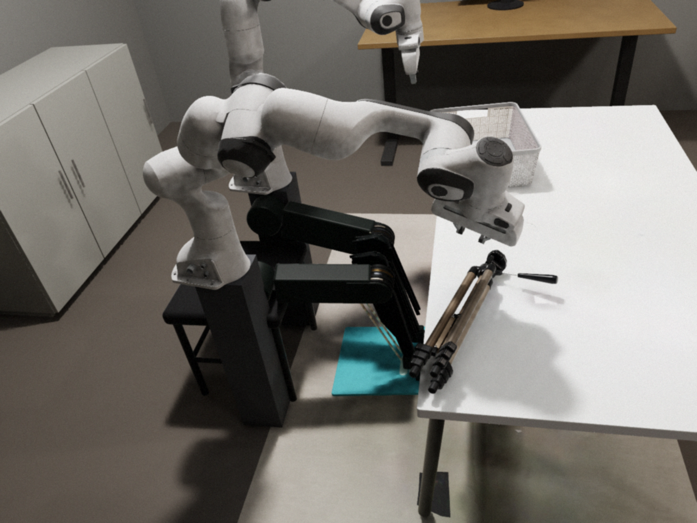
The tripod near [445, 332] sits 1.20m from the camera.
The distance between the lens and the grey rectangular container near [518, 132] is 1.89m.
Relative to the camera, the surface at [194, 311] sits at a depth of 1.80m.
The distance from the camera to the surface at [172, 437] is 1.94m.
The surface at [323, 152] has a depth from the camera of 1.06m.
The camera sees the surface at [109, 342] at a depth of 2.36m.
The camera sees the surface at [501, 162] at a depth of 1.02m.
